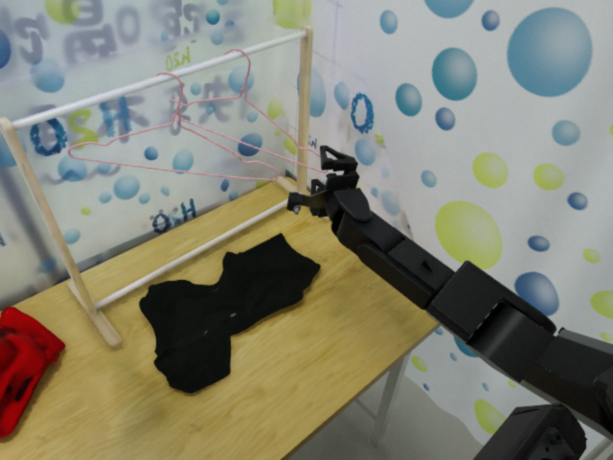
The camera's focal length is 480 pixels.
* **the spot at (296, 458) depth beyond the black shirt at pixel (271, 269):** 43.5 centimetres
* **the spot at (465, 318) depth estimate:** 74.2 centimetres
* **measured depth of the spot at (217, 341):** 94.6 centimetres
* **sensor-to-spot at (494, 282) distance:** 74.9 centimetres
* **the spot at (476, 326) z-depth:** 73.5 centimetres
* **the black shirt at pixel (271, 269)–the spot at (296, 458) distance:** 76.5 centimetres
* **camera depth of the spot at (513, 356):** 70.3 centimetres
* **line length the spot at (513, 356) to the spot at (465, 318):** 8.5 centimetres
